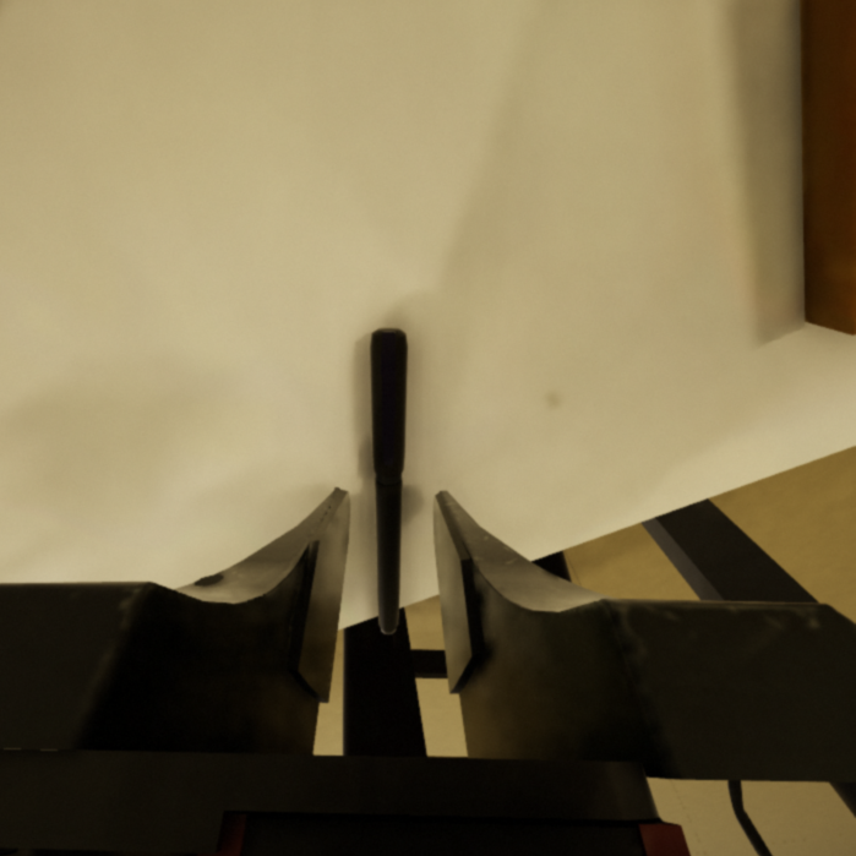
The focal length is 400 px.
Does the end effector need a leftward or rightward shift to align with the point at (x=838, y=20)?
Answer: right
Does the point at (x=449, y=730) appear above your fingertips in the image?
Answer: no
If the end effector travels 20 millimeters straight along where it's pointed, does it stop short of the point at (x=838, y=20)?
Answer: yes
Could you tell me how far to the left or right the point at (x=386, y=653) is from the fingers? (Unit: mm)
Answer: 1 millimeter to the left
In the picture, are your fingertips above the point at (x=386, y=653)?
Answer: yes
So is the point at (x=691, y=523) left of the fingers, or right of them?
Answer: right
